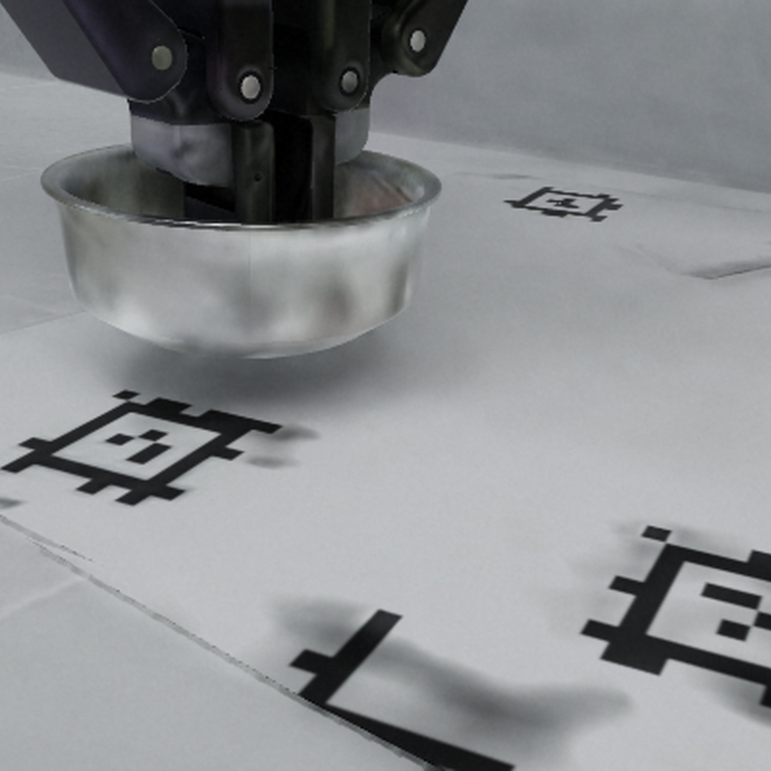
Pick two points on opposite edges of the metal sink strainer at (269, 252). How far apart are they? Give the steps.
Real span ≈ 6.7 cm
Endpoints: (63, 246), (422, 258)
Apparent span = sqrt((422 - 63)^2 + (258 - 246)^2) = 359 px
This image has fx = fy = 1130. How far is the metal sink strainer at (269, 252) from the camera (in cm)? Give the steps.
Distance from the camera = focal length * real span / apparent span = 1130 * 6.7 / 359 = 21.1 cm
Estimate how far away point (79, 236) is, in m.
0.207
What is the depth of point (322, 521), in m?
0.189
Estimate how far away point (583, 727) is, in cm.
14.2
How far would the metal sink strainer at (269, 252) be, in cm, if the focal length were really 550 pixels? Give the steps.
Distance from the camera = focal length * real span / apparent span = 550 * 6.7 / 359 = 10.3 cm
